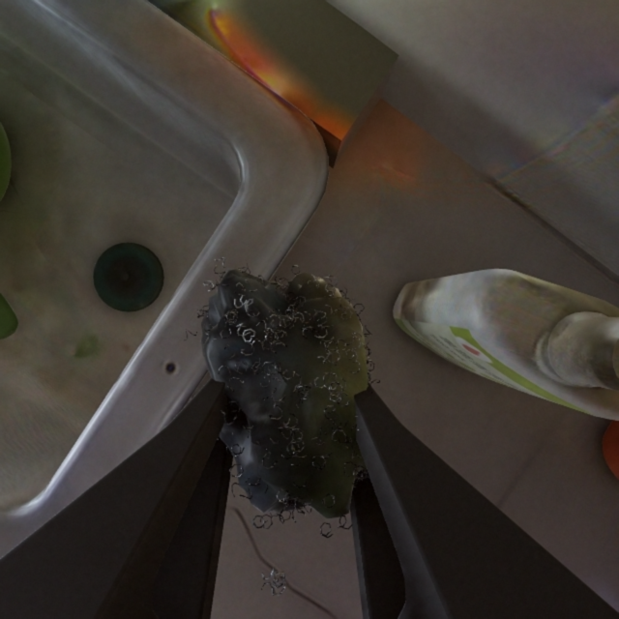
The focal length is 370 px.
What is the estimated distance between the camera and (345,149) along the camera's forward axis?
28.3 centimetres

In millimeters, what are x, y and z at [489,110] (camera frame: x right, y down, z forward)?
(112, -124, 231)

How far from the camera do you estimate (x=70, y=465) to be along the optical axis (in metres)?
0.233

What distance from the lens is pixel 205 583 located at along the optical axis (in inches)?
3.19

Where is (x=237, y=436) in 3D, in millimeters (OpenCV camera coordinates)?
(-18, 32, 95)

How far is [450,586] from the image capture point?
4.2 centimetres

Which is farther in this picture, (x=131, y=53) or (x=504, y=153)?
(x=504, y=153)

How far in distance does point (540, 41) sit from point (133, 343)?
38.9 cm

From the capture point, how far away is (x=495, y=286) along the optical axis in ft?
0.519

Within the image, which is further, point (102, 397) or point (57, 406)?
point (102, 397)

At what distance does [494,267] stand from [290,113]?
192 millimetres

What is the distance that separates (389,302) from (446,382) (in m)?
0.078

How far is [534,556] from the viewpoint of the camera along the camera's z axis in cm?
4.6

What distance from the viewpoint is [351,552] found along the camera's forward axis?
29.0 centimetres

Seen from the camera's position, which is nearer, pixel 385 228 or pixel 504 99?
pixel 504 99

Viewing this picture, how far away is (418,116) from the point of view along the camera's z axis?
278mm

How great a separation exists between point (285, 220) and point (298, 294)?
0.416 feet

